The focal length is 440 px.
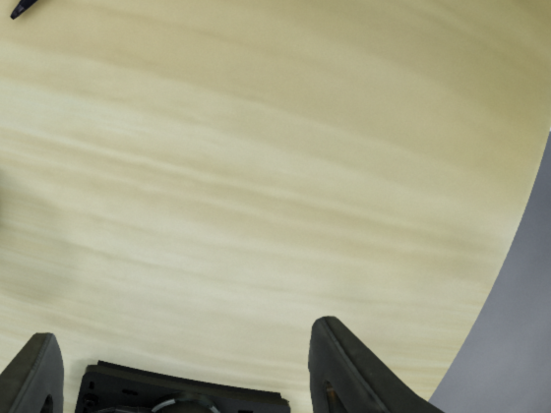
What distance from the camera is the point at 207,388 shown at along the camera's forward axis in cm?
37.4

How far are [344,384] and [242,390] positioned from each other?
1.121 ft

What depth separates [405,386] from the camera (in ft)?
0.252

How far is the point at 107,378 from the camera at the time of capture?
33.9 cm

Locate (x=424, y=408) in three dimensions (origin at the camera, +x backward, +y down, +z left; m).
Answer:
(-0.070, 0.035, -0.028)

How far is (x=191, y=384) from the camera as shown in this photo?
37.1 centimetres

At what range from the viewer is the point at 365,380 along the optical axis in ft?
0.261

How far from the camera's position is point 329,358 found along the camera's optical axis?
0.309 feet

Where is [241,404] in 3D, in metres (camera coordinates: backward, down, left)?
(-0.379, 0.184, 0.023)

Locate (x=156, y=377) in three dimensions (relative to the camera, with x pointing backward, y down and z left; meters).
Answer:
(-0.367, 0.157, 0.101)

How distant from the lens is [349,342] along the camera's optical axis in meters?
0.092

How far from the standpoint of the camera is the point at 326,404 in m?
0.095

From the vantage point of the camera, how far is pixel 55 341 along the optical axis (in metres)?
0.089
